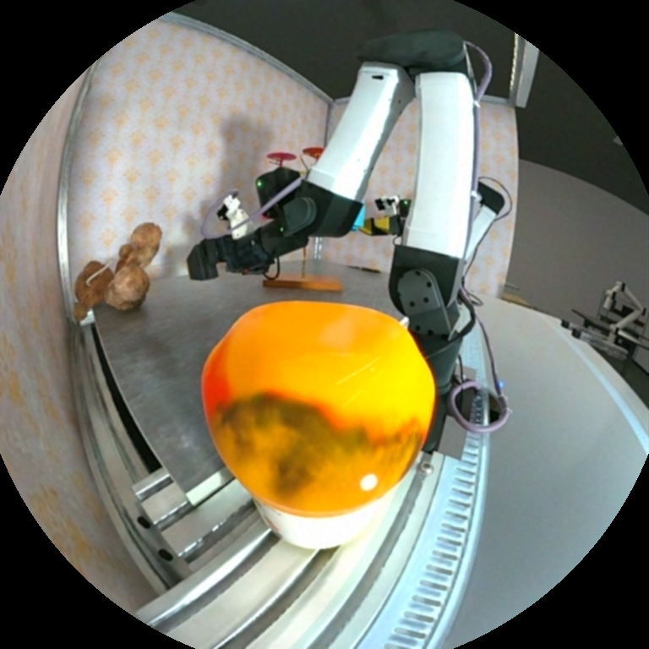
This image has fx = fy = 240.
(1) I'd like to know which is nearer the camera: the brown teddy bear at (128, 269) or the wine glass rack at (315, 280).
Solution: The brown teddy bear, it seems.
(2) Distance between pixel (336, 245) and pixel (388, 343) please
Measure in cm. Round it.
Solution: roughly 129 centimeters
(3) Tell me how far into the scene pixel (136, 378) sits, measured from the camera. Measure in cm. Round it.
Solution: About 21 centimeters from the camera.
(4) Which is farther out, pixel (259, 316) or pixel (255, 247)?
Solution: Looks like pixel (255, 247).
